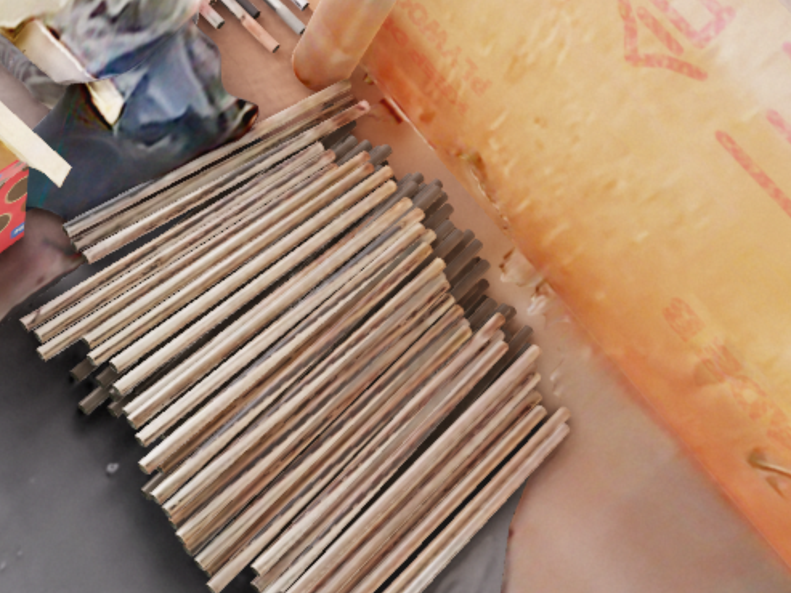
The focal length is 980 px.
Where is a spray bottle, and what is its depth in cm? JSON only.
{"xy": [337, 40], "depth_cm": 98.3}
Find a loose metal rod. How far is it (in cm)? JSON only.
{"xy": [235, 12], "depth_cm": 106.1}
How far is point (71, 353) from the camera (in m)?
0.870
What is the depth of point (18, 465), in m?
0.820
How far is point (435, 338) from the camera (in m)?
0.920
